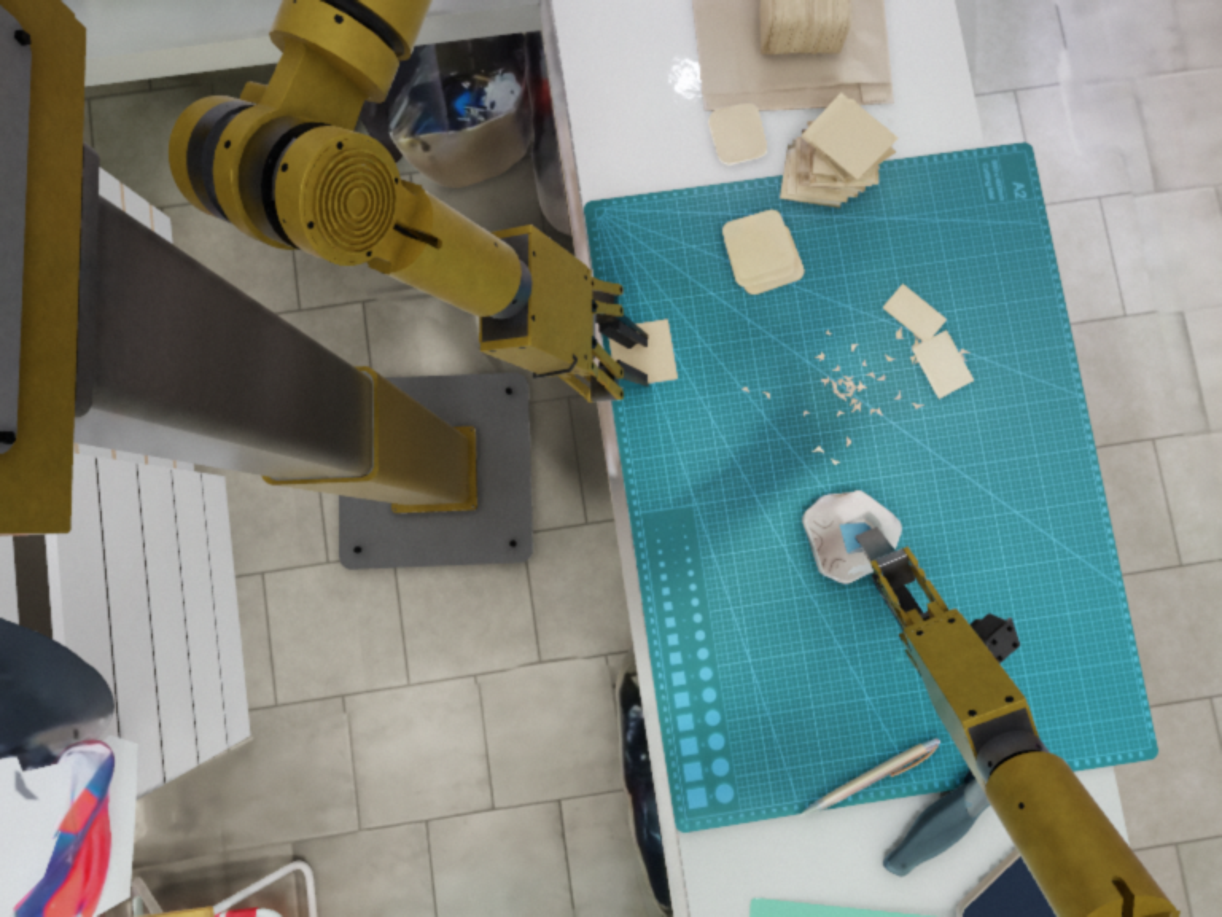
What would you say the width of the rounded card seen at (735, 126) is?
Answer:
~52 mm
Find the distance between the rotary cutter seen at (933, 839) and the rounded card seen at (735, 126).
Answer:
~692 mm
